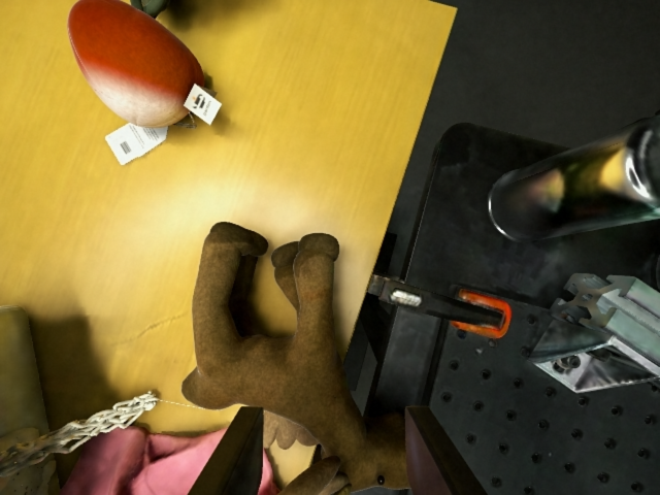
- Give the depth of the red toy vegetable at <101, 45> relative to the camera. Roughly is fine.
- ~6in
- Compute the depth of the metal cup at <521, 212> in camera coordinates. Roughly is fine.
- ~7in
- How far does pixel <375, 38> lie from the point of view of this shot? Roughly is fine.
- ~8in
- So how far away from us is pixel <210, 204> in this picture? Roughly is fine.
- ~8in
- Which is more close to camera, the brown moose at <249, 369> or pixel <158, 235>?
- the brown moose at <249, 369>
